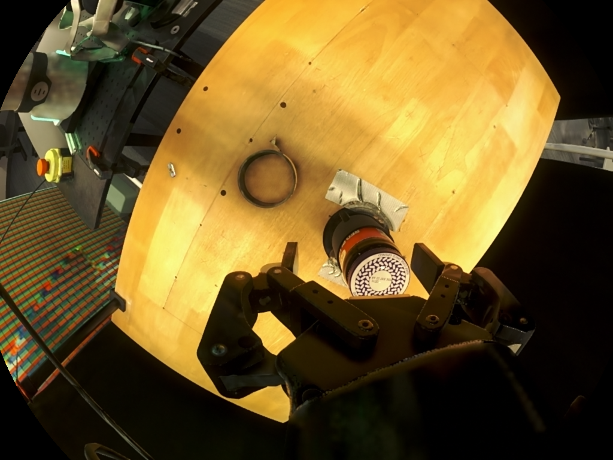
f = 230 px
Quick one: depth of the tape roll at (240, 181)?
Approximately 31 centimetres.
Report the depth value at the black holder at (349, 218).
Around 31 centimetres.
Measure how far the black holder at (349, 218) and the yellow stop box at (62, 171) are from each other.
Close to 65 centimetres.
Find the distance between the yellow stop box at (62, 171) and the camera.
30 centimetres from the camera.
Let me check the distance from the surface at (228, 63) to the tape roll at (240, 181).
They're about 19 centimetres apart.
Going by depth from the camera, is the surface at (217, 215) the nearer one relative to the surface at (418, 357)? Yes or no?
no
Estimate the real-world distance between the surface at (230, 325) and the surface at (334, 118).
Just about 30 centimetres.
